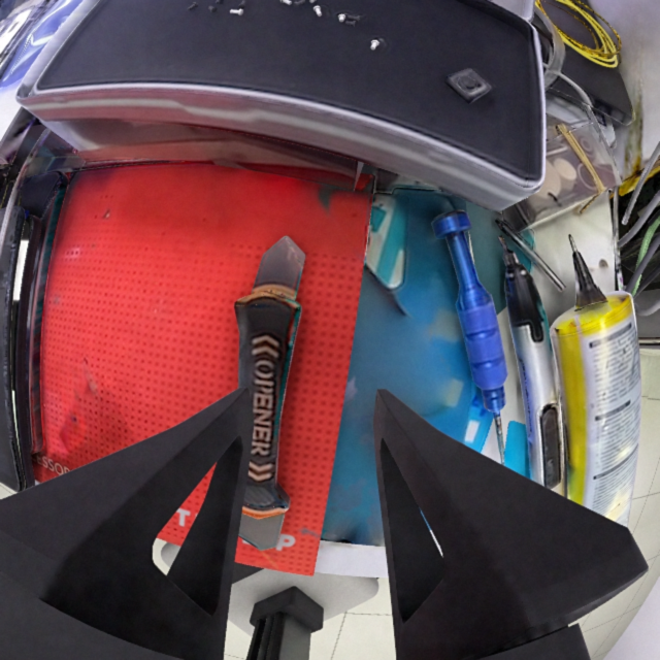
> How far forward along the approach axis does the blue screwdriver at (476,298) sit relative to the gripper's fingertips in cm?
3.5 centimeters
> How far forward along the approach axis does the black phone at (32,236) sit relative to the gripper's fingertips in cm?
5.1 centimeters
> How far forward along the approach axis does the point at (463,345) sit relative to the gripper's fingertips in cm?
4.0 centimeters
